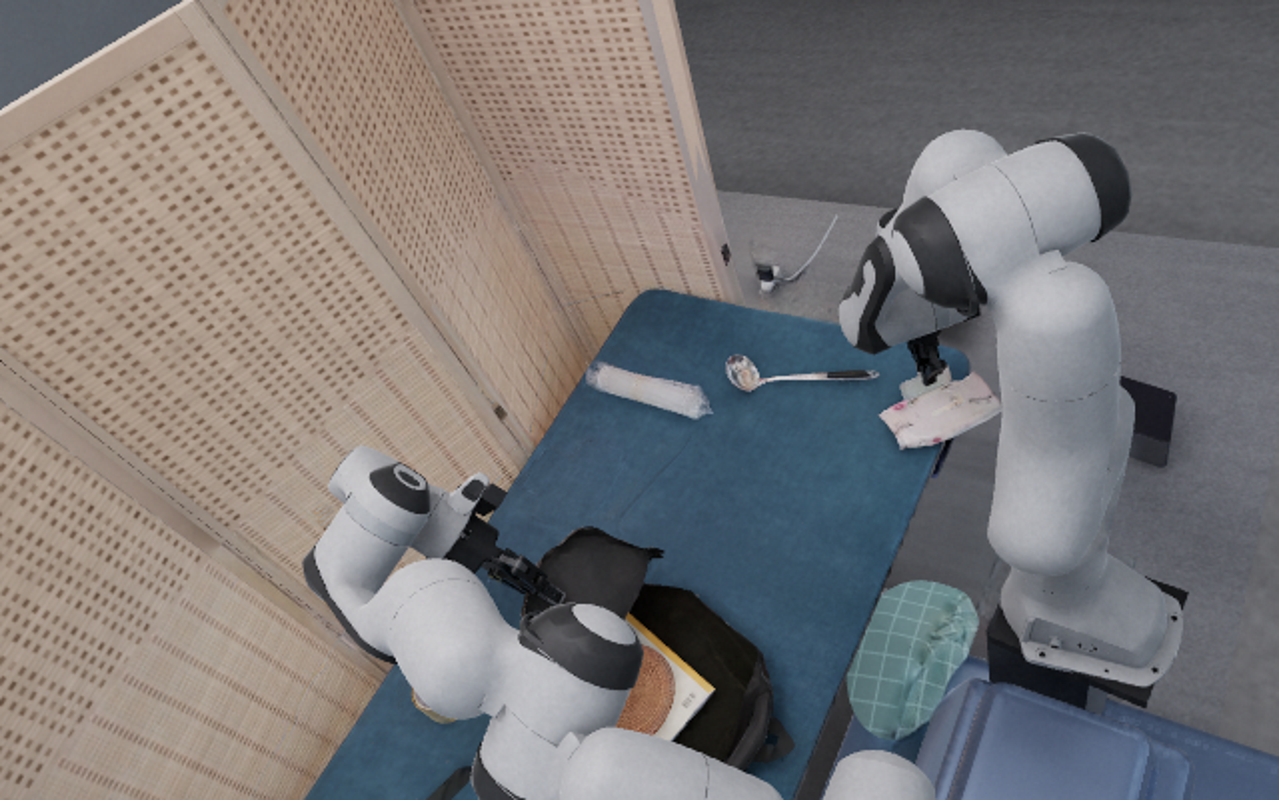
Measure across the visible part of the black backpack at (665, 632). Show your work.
Actual span ≈ 41.2 cm
Opposite edges: (582, 528), (768, 761)
Apparent span = √((768 − 582)² + (761 − 528)²) = 298 px
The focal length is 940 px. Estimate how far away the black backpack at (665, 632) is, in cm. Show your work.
Depth = focal length × actual span ÷ apparent span = 940 × 41.2 ÷ 298 = 130.0 cm
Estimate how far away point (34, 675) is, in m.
1.260
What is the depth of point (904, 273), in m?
0.894
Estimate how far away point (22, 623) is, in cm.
124.5
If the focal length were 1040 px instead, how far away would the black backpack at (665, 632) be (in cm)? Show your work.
Depth = focal length × actual span ÷ apparent span = 1040 × 41.2 ÷ 298 = 143.8 cm
